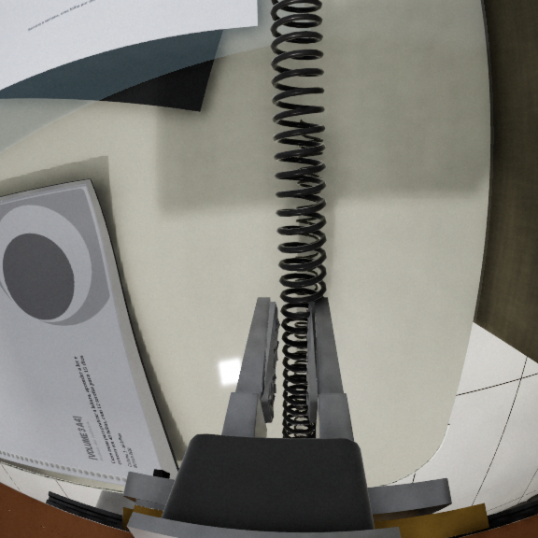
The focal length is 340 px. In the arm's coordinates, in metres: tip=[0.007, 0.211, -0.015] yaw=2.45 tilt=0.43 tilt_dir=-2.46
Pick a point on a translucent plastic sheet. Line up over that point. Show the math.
Translucent plastic sheet: pixel (100, 77)
Where the gripper would land: (287, 271)
Offset right in the picture: about -0.096 m
Offset up in the picture: about 0.108 m
Picture right, in the arm's axes = (cos(yaw), sin(yaw)) = (cos(2.45), sin(2.45)) = (-0.770, 0.638)
Picture up, in the arm's axes = (-sin(yaw), cos(yaw)) = (-0.638, -0.770)
Move = offset right * picture right + offset up * picture up = -0.096 * (-0.770, 0.638) + 0.108 * (-0.638, -0.770) = (0.005, -0.144) m
Goal = tip + move = (0.007, 0.211) + (0.005, -0.144) = (0.012, 0.067) m
Distance to move = sqrt(0.005^2 + (-0.144)^2) = 0.144 m
Lined up to begin with (within 0.02 m)? 0.144 >= 0.02, so no
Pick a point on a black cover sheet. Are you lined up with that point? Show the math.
Black cover sheet: pixel (191, 94)
Where the gripper would land: (287, 271)
Offset right in the picture: about -0.045 m
Offset up in the picture: about 0.091 m
Picture right, in the arm's axes = (cos(yaw), sin(yaw)) = (cos(2.45), sin(2.45)) = (-0.770, 0.638)
Picture up, in the arm's axes = (-sin(yaw), cos(yaw)) = (-0.638, -0.770)
Move = offset right * picture right + offset up * picture up = -0.045 * (-0.770, 0.638) + 0.091 * (-0.638, -0.770) = (-0.023, -0.099) m
Goal = tip + move = (0.007, 0.211) + (-0.023, -0.099) = (-0.016, 0.112) m
Distance to move = sqrt((-0.023)^2 + (-0.099)^2) = 0.102 m
Lined up (within 0.02 m)? 0.102 >= 0.02, so no
